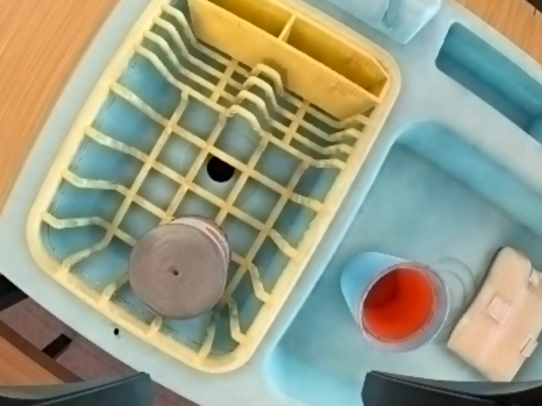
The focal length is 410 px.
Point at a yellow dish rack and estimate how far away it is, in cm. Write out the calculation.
Position in the image: (328, 57)
Opposite edges: (90, 94), (326, 229)
Apparent size = √((326 - 90)² + (229 - 94)²) = 272 px
Real size ≈ 13.2 cm
Depth = focal length · real size / apparent size = 410 · 13.2 / 272 = 19.9 cm
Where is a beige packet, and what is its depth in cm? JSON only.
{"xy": [512, 300], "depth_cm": 23.0}
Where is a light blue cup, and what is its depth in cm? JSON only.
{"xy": [375, 264], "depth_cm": 20.2}
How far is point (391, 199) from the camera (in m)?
0.254
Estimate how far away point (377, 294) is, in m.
0.235
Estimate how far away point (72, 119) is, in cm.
19.8
